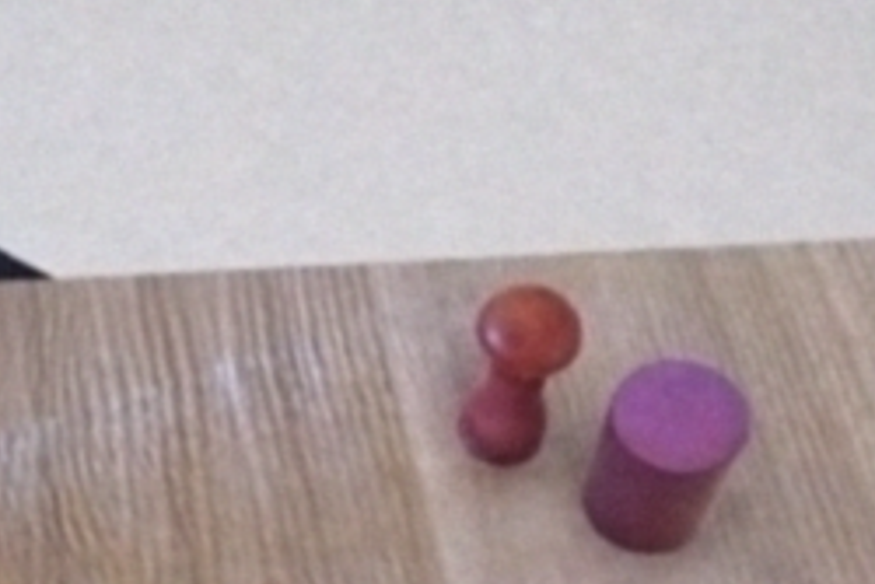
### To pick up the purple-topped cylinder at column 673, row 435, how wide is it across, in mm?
37

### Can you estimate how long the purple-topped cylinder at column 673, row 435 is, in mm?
56

